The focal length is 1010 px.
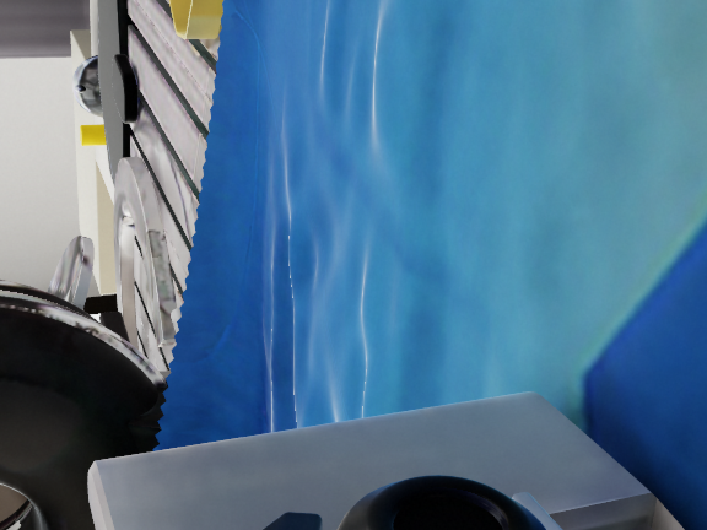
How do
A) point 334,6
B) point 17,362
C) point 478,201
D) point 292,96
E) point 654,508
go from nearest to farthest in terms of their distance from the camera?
1. point 654,508
2. point 478,201
3. point 334,6
4. point 292,96
5. point 17,362

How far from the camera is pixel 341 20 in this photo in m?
0.309

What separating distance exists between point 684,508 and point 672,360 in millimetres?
26

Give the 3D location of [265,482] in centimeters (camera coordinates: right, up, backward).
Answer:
(-1.5, -3.6, -16.8)

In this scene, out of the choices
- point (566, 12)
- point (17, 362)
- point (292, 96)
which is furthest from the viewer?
point (17, 362)

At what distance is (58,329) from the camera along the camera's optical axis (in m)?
0.503

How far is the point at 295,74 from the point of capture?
0.357 metres

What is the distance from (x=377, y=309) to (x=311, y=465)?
12.0cm

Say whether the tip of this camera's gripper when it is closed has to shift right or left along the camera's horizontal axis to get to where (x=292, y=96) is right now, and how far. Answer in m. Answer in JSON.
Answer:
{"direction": "left", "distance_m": 0.029}

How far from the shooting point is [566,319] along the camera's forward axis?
207 millimetres

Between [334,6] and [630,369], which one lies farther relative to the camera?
[334,6]

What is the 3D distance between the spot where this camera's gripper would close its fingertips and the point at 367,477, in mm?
61

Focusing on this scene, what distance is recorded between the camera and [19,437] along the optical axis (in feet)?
1.604

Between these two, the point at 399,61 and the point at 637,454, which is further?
the point at 399,61

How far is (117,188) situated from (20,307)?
180 mm

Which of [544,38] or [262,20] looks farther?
[262,20]

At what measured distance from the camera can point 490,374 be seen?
0.241 metres

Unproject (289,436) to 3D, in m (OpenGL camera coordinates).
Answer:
(-0.012, -0.031, -0.182)

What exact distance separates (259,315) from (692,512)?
0.270m

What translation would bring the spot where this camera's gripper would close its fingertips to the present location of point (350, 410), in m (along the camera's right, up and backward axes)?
(-0.009, -0.013, -0.208)

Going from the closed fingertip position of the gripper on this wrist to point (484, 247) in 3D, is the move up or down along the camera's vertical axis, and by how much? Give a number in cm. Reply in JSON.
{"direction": "up", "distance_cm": 3.7}

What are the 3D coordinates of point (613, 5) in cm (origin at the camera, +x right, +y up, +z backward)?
(4.7, 4.7, -18.3)

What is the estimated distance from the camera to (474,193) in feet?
0.789

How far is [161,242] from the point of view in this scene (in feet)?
1.830

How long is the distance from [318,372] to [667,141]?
19.6cm

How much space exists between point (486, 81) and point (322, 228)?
0.412ft

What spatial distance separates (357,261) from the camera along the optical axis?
309 millimetres
